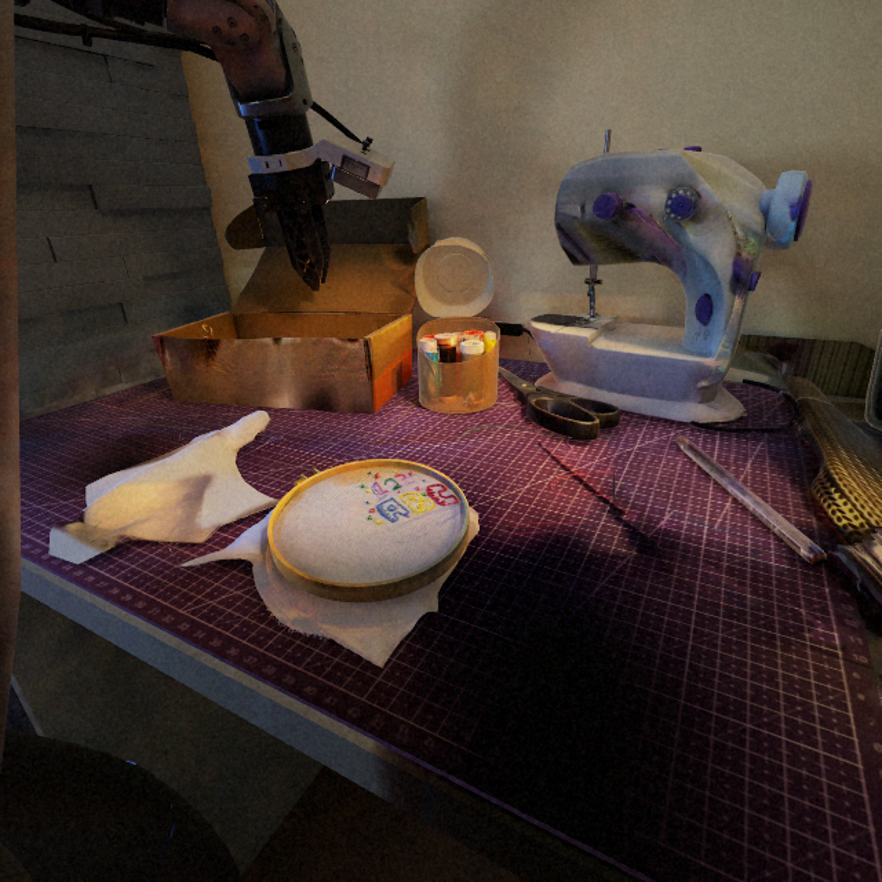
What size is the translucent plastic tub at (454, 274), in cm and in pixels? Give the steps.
Physical size ≈ 15.0 cm
Edges: (455, 237), (460, 413)
Size in the image = sqrt((460 - 455)^2 + (413 - 237)^2) = 176 px
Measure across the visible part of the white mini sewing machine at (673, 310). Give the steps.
Physical size ≈ 18.5 cm
Edges: (651, 416), (706, 153)
Size in the image = sqrt((706 - 651)^2 + (416 - 153)^2) = 269 px
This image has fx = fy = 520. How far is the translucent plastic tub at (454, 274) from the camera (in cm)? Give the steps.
Depth = focal length * physical size / size in the image = 520 * 15.0 / 176 = 44.3 cm
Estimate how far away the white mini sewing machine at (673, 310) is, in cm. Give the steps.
Depth = focal length * physical size / size in the image = 520 * 18.5 / 269 = 35.8 cm
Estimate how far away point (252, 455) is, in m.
0.376
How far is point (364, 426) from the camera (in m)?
0.419
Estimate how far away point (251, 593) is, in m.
0.240
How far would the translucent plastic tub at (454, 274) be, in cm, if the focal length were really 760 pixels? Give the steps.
Depth = focal length * physical size / size in the image = 760 * 15.0 / 176 = 64.8 cm
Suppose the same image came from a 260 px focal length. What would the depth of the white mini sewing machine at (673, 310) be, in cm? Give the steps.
Depth = focal length * physical size / size in the image = 260 * 18.5 / 269 = 17.9 cm
